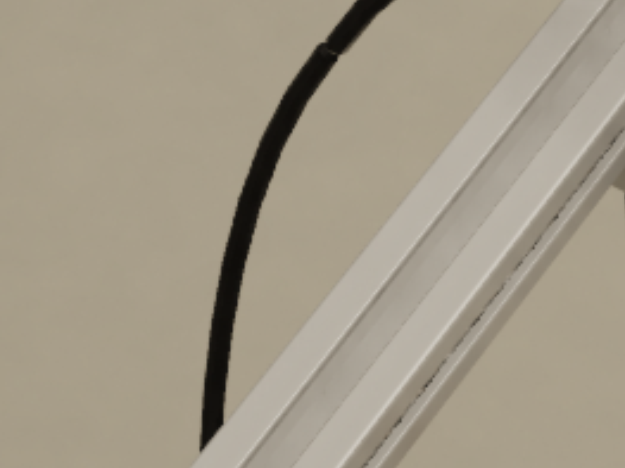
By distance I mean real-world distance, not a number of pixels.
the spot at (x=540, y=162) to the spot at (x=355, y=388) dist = 54 mm.
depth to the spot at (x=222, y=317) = 786 mm.
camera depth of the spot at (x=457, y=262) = 702 mm.
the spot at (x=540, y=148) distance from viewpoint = 716 mm.
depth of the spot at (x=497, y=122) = 719 mm.
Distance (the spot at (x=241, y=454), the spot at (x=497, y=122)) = 77 mm.
